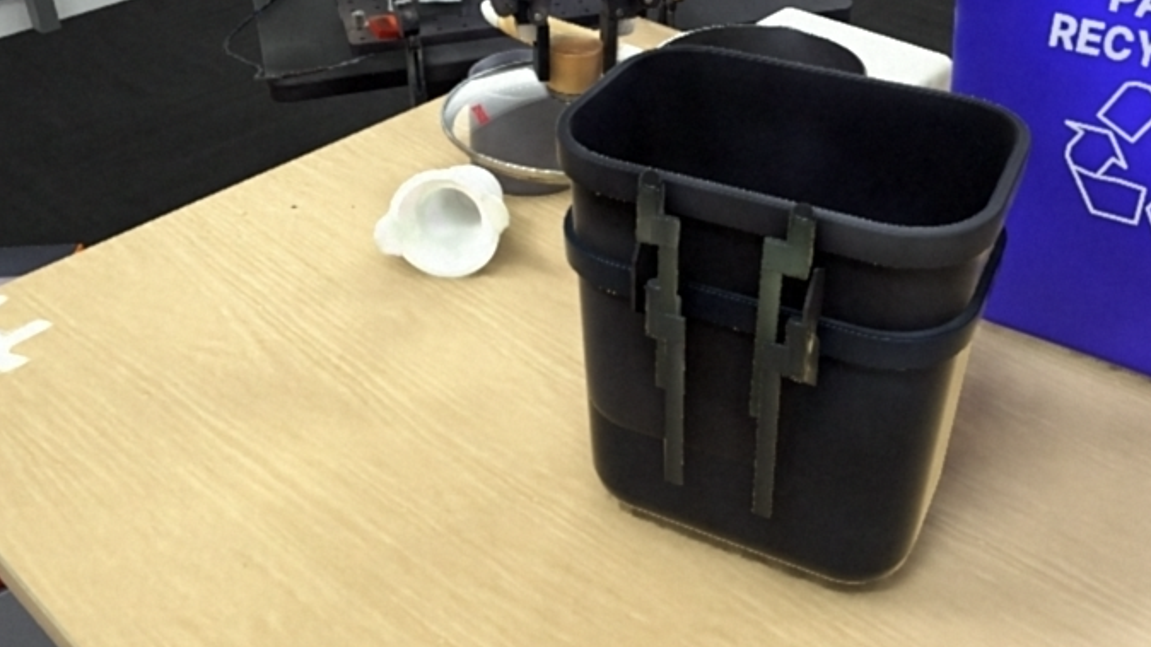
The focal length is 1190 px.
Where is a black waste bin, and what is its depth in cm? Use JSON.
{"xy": [875, 403], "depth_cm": 49.5}
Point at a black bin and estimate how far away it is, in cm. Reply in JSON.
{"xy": [714, 152], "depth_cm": 60.7}
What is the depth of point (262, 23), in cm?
123.6
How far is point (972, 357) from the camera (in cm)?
72.6
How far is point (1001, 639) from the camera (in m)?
0.552
